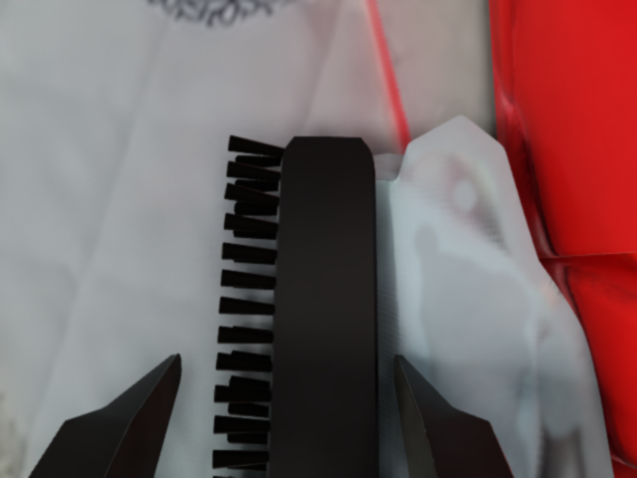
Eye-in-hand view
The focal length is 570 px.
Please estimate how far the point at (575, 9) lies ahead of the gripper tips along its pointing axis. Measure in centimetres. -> Around 2.0 cm forward.
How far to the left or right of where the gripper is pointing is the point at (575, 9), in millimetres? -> From here, 65 mm to the right.
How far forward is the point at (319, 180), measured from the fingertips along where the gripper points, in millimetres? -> Around 18 mm to go.
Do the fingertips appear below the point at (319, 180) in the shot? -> Yes.
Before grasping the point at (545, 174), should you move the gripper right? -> yes
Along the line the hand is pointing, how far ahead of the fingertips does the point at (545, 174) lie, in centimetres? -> Roughly 1.3 cm ahead of the tips.
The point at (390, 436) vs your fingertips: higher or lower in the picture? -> In the picture, the point at (390, 436) appears lower than the fingertips.
